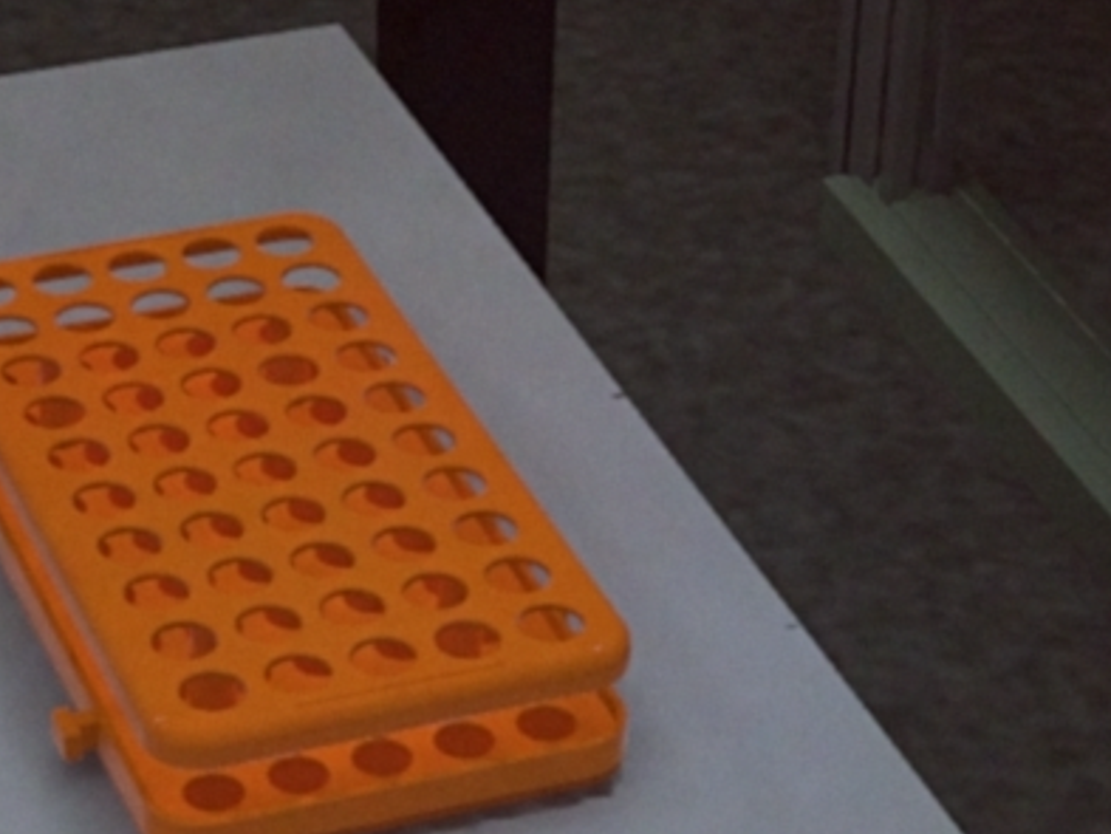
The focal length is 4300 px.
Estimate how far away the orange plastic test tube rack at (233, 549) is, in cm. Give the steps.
Real size ~ 13.3 cm
Opposite edges: (41, 644), (479, 421)
Apparent size = sqrt((479 - 41)**2 + (644 - 421)**2) = 492 px
Distance from the camera = focal length * real size / apparent size = 4300 * 13.3 / 492 = 116.2 cm
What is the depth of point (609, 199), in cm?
253.8
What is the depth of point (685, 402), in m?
2.35
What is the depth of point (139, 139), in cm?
137.5
